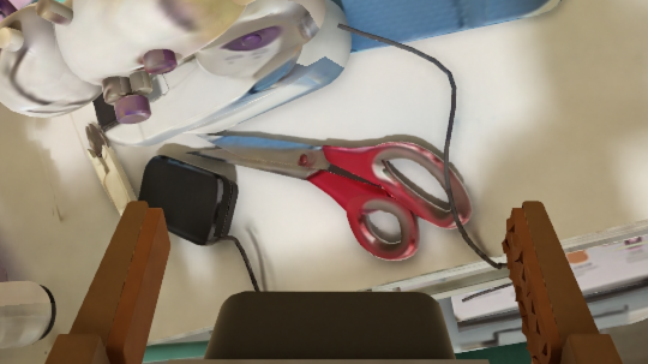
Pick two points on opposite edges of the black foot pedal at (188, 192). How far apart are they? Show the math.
Real span ≈ 6.0 cm
Edge pixels: (175, 234), (198, 165)
Span in pixels = √((198 − 175)² + (234 − 165)²) = 73 px
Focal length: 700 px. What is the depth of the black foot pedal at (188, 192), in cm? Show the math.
Distance = focal length × real span ÷ span in pixels = 700 × 6.0 ÷ 73 = 57.5 cm
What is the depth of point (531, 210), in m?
0.144
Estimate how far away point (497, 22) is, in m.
0.502
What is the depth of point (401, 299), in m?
0.072
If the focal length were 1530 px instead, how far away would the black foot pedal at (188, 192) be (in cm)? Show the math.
Distance = focal length × real span ÷ span in pixels = 1530 × 6.0 ÷ 73 = 125.8 cm
